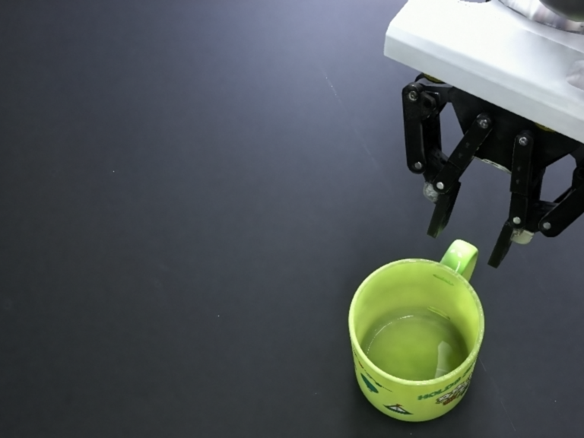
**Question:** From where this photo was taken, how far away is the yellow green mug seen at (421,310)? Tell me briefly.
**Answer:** Roughly 67.8cm.

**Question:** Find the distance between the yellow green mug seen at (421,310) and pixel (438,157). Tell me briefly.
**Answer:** roughly 13.3cm

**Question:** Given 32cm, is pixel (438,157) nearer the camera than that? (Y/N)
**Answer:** N

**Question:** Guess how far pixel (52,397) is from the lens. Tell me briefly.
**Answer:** The depth is 68.9cm.

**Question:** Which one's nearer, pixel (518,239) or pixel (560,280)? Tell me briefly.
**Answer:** Going with pixel (518,239).

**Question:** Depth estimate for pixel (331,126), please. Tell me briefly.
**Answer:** Its depth is about 77.0cm.

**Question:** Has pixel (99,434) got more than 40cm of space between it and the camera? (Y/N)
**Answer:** Y

